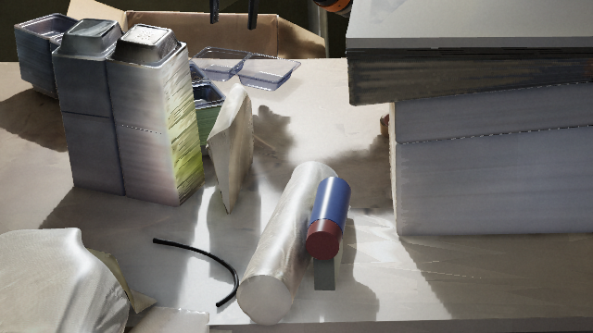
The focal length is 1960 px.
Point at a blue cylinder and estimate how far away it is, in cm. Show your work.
Position in the image: (323, 230)
Edges: (311, 214), (345, 222)
Span in pixels = sqrt((345 - 311)^2 + (222 - 214)^2) = 35 px
True span ≈ 5.3 cm
Distance = focal length * true span / span in pixels = 1960 * 5.3 / 35 = 296.8 cm
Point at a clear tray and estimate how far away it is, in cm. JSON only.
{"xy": [239, 64], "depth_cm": 371.0}
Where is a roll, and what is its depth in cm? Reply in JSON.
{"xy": [267, 295], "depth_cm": 289.9}
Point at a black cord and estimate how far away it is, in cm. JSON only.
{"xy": [234, 274], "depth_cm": 304.3}
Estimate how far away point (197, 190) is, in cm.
332.3
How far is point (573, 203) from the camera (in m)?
3.120
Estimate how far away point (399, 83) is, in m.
3.011
